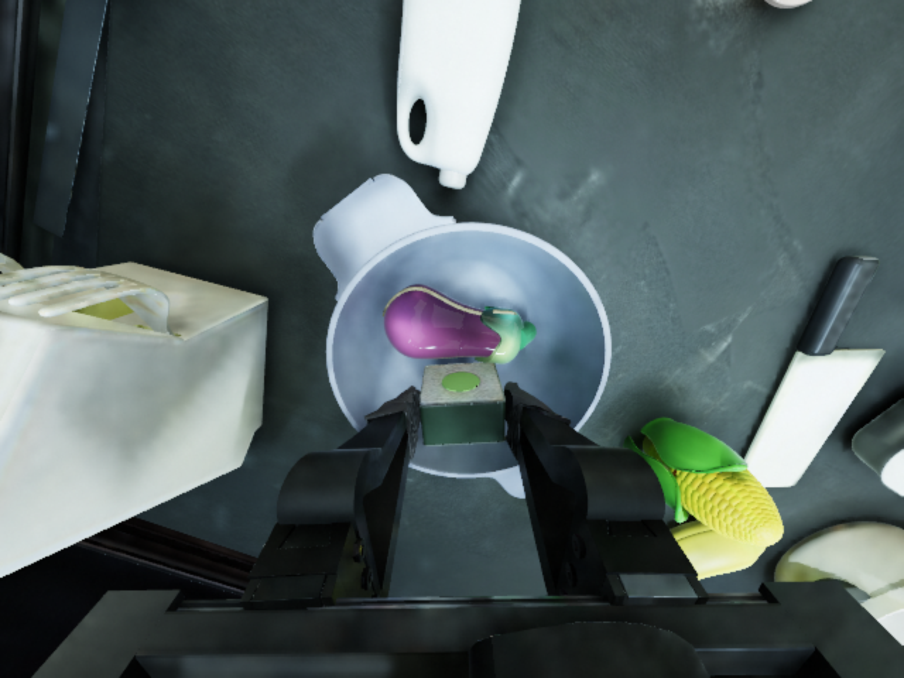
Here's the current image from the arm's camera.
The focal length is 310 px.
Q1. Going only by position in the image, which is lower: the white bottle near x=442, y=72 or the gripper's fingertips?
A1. The gripper's fingertips are lower in the image.

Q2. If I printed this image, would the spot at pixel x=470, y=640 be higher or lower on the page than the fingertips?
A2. The spot at pixel x=470, y=640 is lower in the image.

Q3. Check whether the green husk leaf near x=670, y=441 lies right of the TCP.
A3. yes

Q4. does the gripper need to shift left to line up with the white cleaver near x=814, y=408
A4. no

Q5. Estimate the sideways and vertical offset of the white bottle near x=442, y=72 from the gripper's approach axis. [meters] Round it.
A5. Aligning the claw with the white bottle near x=442, y=72 in the gripper's own frame takes 0.01 meters to the left and 0.13 meters up.

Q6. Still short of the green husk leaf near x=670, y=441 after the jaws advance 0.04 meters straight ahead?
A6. no

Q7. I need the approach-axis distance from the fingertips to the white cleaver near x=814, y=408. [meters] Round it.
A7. 0.04 meters more.

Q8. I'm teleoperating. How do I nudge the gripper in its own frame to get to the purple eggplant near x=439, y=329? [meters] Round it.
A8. The gripper should go 0.01 meters to the left, 0.03 meters up and 0.01 meters forward.

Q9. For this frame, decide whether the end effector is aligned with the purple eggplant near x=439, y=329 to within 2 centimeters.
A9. no

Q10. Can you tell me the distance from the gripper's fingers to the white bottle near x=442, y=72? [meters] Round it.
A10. roughly 0.13 meters

